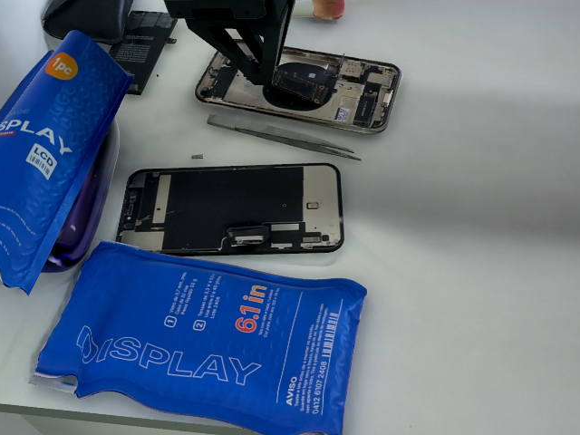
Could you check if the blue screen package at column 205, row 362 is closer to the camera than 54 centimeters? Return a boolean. true
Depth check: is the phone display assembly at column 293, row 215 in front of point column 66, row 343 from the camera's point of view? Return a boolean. false
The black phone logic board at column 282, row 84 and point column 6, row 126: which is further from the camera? black phone logic board at column 282, row 84
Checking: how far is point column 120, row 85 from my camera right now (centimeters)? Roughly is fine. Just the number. 42
